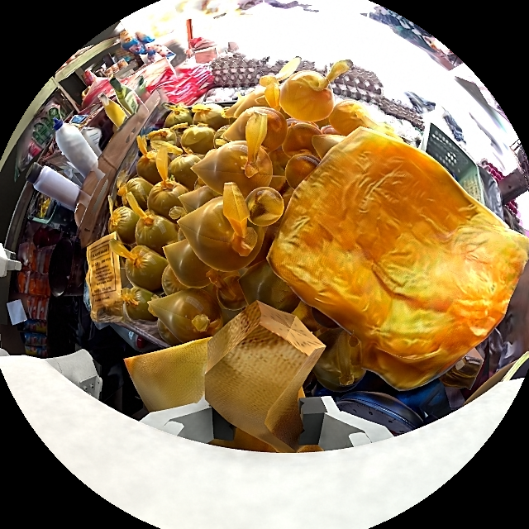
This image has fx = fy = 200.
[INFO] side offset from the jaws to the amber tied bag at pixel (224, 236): 68mm left
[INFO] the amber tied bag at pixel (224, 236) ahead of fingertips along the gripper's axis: 168mm
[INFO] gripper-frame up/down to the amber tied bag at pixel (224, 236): 138mm up
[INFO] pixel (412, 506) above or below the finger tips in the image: below
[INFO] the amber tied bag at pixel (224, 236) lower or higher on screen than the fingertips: higher
